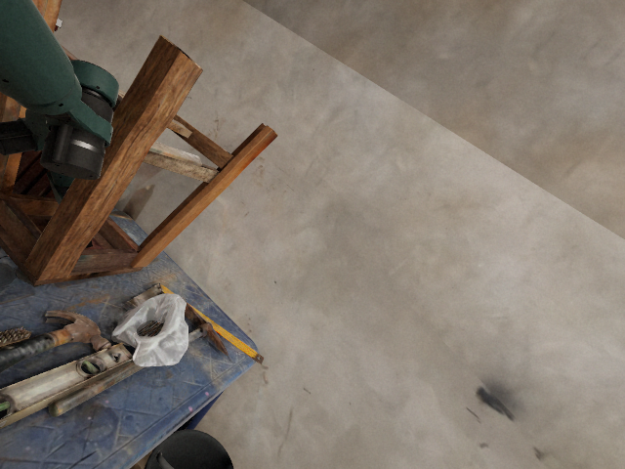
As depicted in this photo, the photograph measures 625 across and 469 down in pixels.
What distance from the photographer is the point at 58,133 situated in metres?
0.340

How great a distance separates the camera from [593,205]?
0.710 meters

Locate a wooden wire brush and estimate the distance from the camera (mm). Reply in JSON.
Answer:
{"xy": [4, 338], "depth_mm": 495}

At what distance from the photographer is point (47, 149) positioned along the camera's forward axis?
34.8cm

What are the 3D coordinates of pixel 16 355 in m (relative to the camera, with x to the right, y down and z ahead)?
(-0.475, 0.193, 0.477)

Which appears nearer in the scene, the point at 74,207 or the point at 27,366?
the point at 27,366

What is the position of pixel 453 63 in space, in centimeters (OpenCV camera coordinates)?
(38.2, -46.4, 80.7)

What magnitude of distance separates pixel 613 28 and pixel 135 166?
3.680 feet

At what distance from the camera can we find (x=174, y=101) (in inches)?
20.32

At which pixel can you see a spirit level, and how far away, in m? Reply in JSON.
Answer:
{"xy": [21, 396], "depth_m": 0.446}

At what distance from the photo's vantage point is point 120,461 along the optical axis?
47.0 centimetres

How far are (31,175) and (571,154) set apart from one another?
175.2 centimetres

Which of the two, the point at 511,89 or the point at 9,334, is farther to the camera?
the point at 511,89

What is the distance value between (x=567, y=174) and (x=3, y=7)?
98.2 cm

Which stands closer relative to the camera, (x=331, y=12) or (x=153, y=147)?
(x=153, y=147)

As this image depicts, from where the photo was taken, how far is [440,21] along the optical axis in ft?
2.684

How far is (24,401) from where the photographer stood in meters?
0.444

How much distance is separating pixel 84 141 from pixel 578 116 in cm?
100.6

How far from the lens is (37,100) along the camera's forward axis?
27.0 cm
